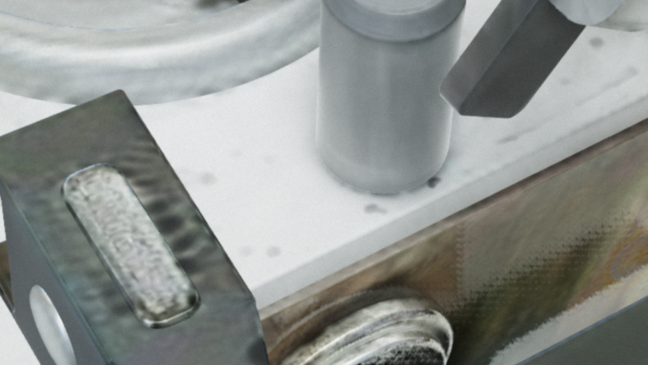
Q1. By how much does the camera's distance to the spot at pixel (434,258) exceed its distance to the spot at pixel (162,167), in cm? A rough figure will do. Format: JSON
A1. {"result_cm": 24}

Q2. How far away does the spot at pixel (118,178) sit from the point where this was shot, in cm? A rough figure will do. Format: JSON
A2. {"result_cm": 21}

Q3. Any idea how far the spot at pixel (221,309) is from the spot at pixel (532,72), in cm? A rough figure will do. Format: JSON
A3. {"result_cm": 20}

